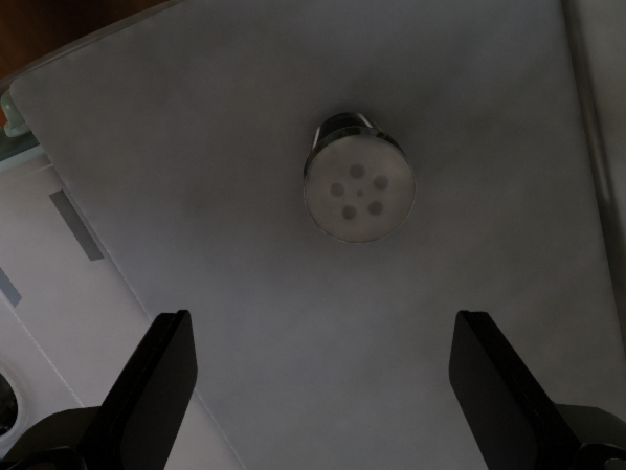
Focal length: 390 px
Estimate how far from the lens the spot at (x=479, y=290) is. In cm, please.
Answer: 25.1 cm or so.
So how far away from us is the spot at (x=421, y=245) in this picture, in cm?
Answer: That's 24.0 cm.
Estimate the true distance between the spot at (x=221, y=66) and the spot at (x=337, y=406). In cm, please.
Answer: It comes to 24.1 cm.
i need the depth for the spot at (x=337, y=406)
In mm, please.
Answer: About 291 mm.
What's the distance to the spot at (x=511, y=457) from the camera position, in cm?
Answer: It's about 7.2 cm away.
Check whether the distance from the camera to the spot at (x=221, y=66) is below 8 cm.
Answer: No.
